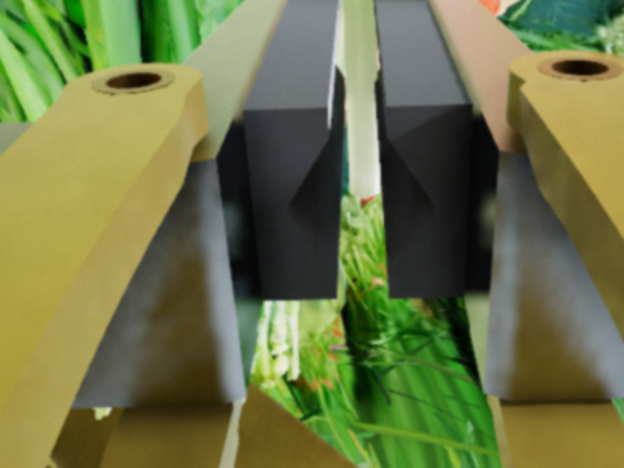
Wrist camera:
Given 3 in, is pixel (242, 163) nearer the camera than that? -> Yes
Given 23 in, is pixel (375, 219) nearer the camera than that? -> No
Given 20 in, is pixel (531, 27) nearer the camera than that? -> No
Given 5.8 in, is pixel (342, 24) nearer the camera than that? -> No
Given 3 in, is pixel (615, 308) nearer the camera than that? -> Yes
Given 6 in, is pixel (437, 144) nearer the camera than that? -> Yes
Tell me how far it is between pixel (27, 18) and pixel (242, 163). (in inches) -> 6.2
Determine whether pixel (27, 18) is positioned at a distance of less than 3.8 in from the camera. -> No
